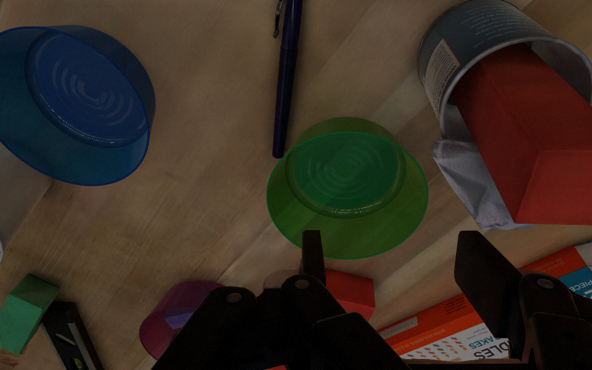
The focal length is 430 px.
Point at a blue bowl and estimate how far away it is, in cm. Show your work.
Location: (90, 112)
Edges: (77, 25), (77, 184)
Apparent span = 184 - 25 = 159 px
Real span ~ 12.0 cm
Depth = focal length * real span / apparent span = 430 * 12.0 / 159 = 32.5 cm
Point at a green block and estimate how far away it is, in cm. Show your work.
Location: (16, 327)
Edges: (2, 348), (41, 278)
Apparent span = sqrt((41 - 2)**2 + (348 - 278)**2) = 80 px
Real span ~ 8.3 cm
Depth = focal length * real span / apparent span = 430 * 8.3 / 80 = 44.6 cm
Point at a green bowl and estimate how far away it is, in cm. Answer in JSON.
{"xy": [362, 216], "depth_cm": 37.5}
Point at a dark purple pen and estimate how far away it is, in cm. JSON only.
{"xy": [279, 138], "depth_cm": 33.2}
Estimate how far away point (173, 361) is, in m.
0.089
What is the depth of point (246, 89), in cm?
32.1
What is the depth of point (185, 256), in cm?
43.3
